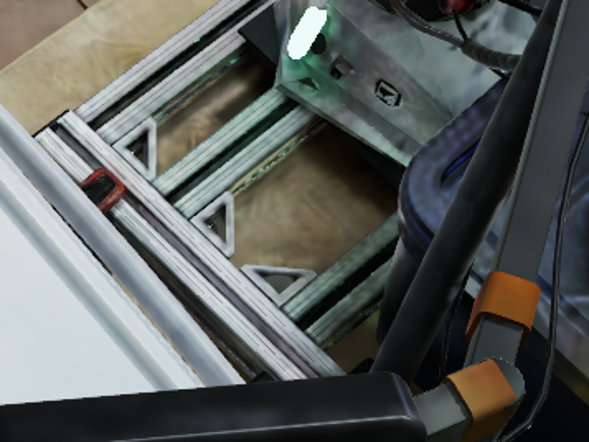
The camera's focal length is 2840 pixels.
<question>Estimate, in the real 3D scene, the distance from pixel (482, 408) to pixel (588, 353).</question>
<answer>55 cm.</answer>
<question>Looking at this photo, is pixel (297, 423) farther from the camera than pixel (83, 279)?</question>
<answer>No.</answer>
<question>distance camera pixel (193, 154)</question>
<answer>197 cm.</answer>
